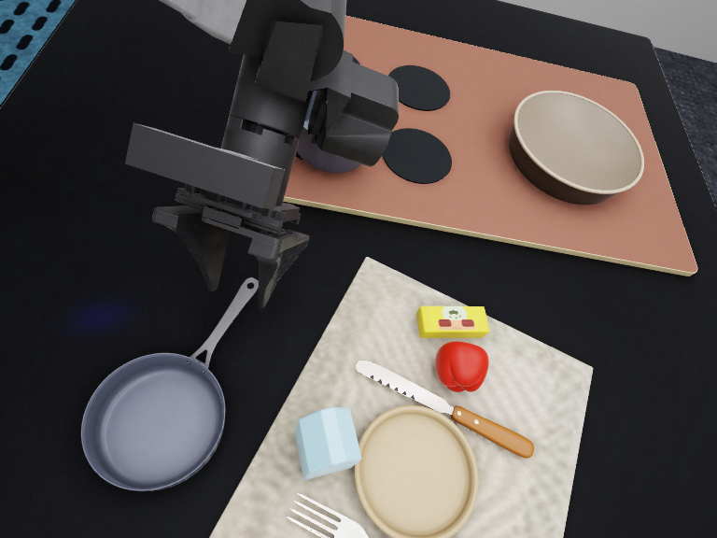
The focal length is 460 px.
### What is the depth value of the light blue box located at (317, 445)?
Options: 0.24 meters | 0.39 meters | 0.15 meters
0.39 meters

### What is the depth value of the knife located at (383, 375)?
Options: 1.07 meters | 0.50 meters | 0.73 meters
0.50 meters

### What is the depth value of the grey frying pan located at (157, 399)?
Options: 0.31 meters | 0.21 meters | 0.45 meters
0.45 meters

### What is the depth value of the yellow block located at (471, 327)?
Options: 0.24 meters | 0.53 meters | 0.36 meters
0.53 meters

